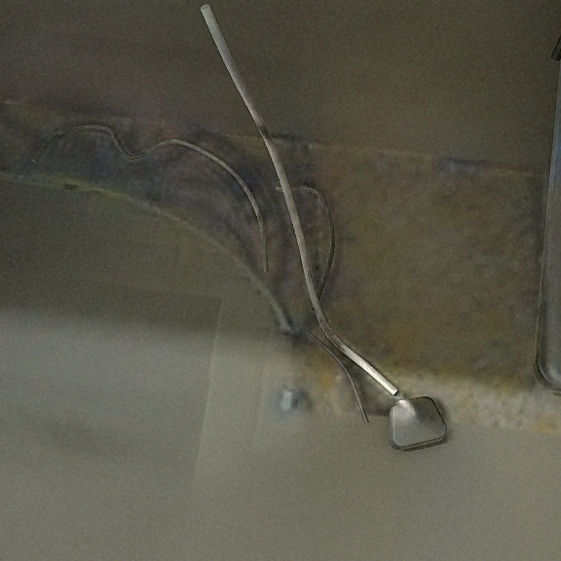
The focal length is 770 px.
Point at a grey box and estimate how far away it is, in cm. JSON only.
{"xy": [418, 427], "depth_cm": 91.2}
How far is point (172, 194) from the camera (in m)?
1.032
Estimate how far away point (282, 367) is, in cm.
95.1
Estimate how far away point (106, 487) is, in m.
0.876
